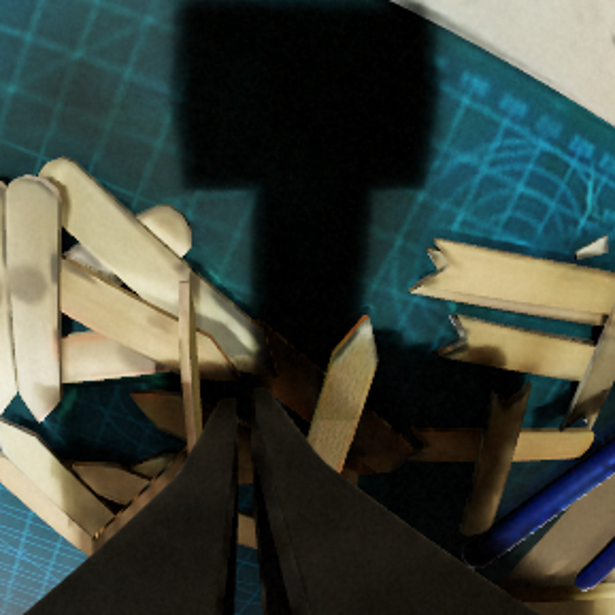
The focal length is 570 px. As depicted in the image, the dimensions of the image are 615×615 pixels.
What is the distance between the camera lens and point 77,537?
0.462 feet

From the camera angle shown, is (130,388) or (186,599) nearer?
(186,599)

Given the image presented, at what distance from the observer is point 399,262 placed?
118 mm

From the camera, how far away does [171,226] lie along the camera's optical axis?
0.106 metres

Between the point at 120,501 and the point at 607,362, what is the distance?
12.5 cm

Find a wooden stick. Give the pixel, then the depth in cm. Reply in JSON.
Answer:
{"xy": [190, 403], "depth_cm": 10.4}

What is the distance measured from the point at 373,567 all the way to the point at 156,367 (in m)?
0.076

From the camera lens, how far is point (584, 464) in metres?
0.153

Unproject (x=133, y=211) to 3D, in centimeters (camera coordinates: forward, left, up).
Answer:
(10.5, 3.4, 1.8)

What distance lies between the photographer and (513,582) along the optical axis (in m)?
0.191

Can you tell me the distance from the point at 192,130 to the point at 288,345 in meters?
0.048

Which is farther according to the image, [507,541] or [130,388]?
[507,541]

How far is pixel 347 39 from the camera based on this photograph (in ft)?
0.313

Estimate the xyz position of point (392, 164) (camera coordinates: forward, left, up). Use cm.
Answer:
(10.8, -1.7, 2.7)

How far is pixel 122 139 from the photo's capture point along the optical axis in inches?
3.88

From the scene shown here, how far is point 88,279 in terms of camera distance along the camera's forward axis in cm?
10.4

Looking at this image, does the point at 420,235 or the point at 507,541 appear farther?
the point at 507,541

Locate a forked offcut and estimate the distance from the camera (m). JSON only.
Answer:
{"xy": [550, 284], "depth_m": 0.121}

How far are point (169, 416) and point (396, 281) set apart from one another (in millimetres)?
57
